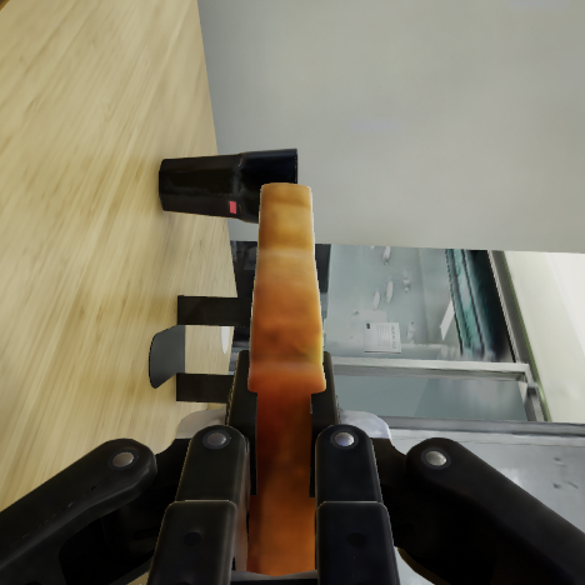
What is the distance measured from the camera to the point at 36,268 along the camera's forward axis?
296mm

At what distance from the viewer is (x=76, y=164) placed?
1.129ft

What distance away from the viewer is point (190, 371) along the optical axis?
685 millimetres

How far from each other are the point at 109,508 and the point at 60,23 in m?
0.308

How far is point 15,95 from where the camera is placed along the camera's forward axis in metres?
0.273

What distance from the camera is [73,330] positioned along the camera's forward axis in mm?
343

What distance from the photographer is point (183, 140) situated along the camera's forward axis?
0.620 meters

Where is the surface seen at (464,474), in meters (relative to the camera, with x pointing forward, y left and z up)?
(0.105, -0.033, -0.035)

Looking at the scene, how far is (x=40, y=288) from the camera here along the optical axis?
301 millimetres

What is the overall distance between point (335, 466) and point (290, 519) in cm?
3.4

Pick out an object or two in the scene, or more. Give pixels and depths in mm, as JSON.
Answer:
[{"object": "black bookend", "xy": [234, 311], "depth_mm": 600}, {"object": "black cup", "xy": [198, 184], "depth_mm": 517}]

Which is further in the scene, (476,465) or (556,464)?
(556,464)

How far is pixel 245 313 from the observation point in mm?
599

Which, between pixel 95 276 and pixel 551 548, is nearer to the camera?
pixel 551 548

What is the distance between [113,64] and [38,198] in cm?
15.7

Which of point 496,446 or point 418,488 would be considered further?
point 496,446

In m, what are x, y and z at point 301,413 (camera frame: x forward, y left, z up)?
(0.133, -0.002, -0.030)

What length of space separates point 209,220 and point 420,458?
0.707 metres
